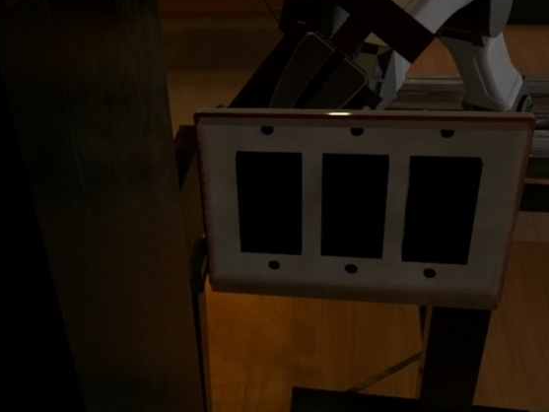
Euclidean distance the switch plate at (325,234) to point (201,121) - 100 mm
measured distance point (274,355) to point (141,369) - 1114 mm
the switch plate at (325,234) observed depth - 407 mm
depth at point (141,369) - 762 mm
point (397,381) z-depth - 1781 mm
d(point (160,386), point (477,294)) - 519 mm
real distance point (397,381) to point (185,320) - 943 mm
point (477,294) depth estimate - 432 mm
